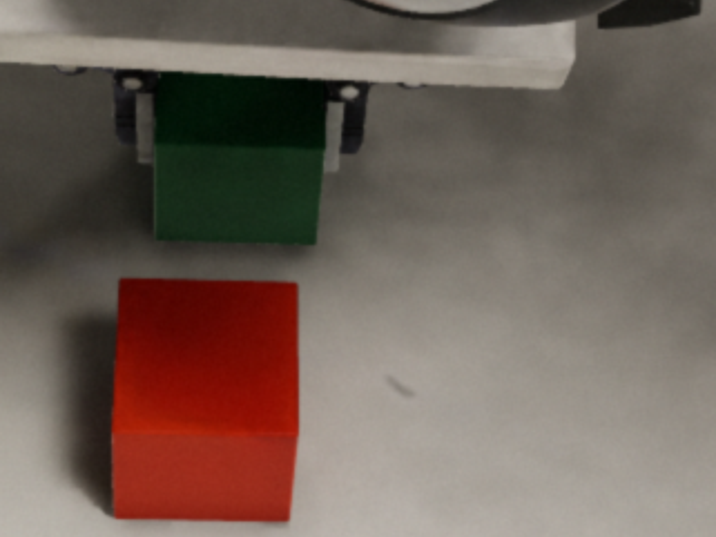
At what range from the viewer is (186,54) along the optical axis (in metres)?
0.52

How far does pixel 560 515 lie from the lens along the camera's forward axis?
0.67 meters

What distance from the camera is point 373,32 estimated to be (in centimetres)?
51.2

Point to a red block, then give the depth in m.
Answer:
(208, 440), 0.617 m

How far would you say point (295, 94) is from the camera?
0.68 metres

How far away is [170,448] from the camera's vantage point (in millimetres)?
621

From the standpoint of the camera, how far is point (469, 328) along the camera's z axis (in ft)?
2.29

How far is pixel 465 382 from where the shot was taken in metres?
0.69

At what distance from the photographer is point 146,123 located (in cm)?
68.2
